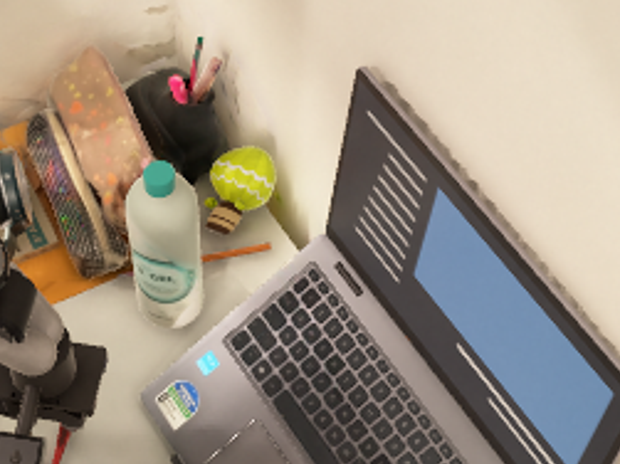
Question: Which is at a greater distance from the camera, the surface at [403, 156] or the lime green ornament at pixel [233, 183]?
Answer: Measured from the camera, the farther of the surface at [403, 156] and the lime green ornament at pixel [233, 183] is the lime green ornament at pixel [233, 183].

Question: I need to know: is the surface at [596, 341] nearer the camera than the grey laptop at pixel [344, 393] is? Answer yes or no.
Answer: yes

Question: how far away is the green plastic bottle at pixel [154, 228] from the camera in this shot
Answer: The camera's distance to the green plastic bottle at pixel [154, 228] comes out to 1.33 metres.

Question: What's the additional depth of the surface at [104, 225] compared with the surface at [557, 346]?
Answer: From the viewpoint, the surface at [104, 225] is farther than the surface at [557, 346] by approximately 0.36 metres.

